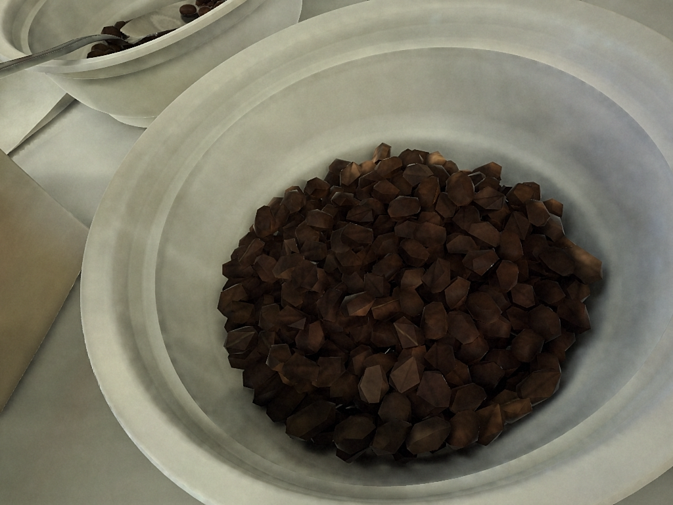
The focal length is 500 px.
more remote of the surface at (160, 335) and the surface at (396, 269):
the surface at (396, 269)
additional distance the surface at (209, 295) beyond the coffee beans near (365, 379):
28 mm
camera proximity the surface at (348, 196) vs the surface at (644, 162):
the surface at (644, 162)
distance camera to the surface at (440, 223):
149 mm
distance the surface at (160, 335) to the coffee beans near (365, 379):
52 mm
